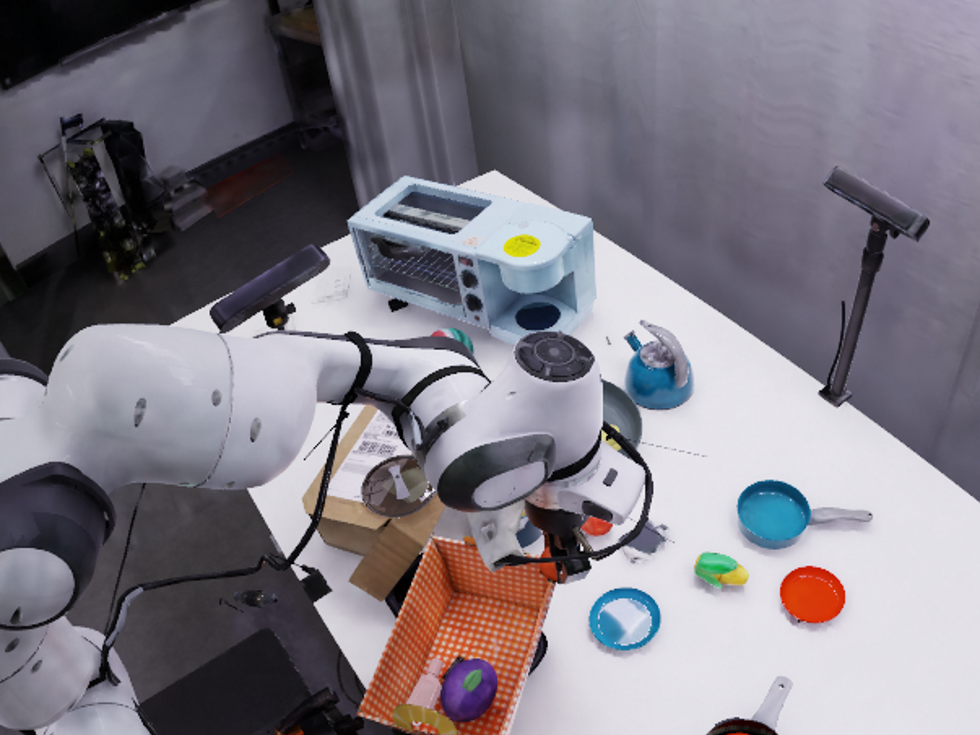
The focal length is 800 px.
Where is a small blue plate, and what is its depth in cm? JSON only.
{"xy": [629, 613], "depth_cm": 108.7}
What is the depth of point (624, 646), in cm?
105.5
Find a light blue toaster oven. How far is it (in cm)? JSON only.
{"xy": [423, 221], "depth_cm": 148.9}
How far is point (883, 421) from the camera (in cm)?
189.4
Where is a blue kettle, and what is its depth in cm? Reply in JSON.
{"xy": [668, 381], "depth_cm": 130.7}
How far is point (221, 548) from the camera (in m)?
2.218
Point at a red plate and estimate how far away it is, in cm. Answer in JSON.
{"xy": [805, 594], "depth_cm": 107.3}
